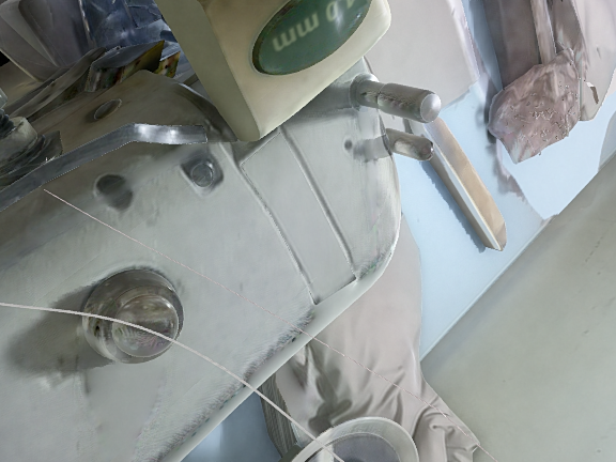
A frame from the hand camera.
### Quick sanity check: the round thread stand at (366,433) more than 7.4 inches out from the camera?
Yes.

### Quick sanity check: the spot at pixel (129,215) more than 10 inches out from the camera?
No.

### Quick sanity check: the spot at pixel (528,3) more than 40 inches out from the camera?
No.

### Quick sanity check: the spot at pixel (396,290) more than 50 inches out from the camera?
No.

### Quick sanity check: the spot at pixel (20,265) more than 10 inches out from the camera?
No.

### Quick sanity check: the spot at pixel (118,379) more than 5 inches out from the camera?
Yes.

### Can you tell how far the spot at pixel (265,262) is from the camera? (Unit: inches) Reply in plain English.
Around 9.1 inches.

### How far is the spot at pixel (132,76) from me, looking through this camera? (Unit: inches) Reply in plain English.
9.4 inches.

